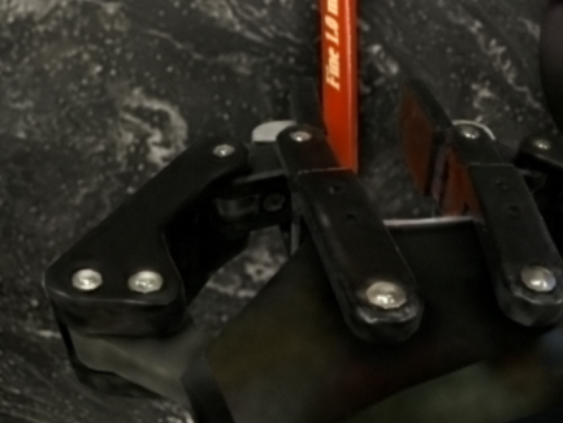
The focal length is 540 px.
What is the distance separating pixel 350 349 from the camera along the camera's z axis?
0.077 metres

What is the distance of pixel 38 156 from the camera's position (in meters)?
0.196

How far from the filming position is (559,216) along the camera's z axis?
0.417 feet

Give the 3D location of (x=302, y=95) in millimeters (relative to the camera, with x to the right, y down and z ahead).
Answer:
(6, -33, 151)

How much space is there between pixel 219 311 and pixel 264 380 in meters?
0.147

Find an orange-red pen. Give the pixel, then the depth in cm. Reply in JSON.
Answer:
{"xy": [341, 52], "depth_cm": 17.8}

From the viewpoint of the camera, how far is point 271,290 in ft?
0.290

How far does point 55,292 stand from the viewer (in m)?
0.082

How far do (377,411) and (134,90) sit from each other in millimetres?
169

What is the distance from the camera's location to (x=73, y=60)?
0.612 ft

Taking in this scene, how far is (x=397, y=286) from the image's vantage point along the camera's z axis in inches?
3.13

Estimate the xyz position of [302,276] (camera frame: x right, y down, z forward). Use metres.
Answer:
(0.004, 0.011, 0.091)

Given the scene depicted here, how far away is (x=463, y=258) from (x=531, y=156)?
0.044 metres

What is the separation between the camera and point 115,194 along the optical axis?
0.661ft
